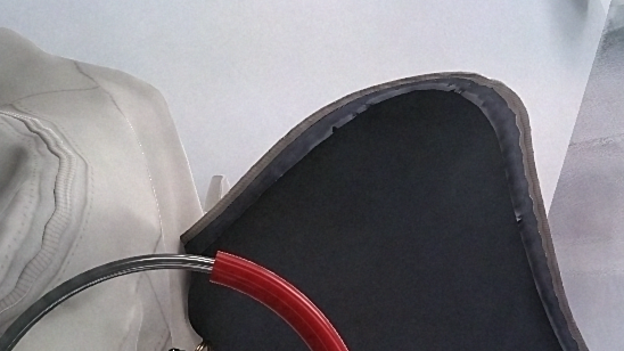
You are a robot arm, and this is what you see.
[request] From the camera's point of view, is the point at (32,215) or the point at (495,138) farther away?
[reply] The farther one is the point at (495,138).
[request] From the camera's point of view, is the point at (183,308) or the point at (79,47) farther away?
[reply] The farther one is the point at (79,47).
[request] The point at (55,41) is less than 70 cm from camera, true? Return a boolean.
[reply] true
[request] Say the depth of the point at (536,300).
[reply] Somewhere near 41.7 cm.
